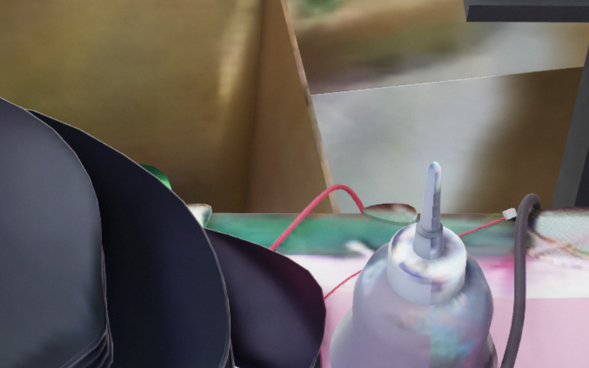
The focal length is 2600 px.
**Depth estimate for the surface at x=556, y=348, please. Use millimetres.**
1174 millimeters

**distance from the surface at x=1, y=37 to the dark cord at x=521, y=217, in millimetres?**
701 millimeters

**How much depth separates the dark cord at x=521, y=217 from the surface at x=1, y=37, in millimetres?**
619 millimeters

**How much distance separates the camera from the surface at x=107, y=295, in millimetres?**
1112 millimeters

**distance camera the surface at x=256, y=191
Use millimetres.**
1941 millimeters

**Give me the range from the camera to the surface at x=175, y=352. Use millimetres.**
1095 millimeters

